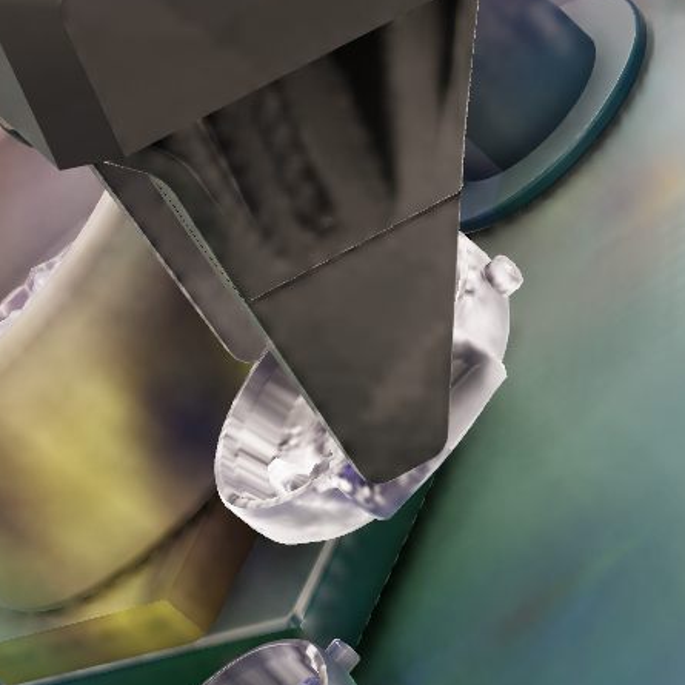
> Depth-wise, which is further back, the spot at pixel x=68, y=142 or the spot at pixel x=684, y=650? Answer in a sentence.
I think the spot at pixel x=684, y=650.
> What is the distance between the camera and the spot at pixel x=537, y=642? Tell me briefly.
524 mm or so.
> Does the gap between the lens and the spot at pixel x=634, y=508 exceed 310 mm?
yes
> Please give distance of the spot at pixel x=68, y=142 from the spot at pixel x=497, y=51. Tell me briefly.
Approximately 255 mm.
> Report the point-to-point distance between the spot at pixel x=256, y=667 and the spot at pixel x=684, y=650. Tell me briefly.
Around 86 mm, point to point.
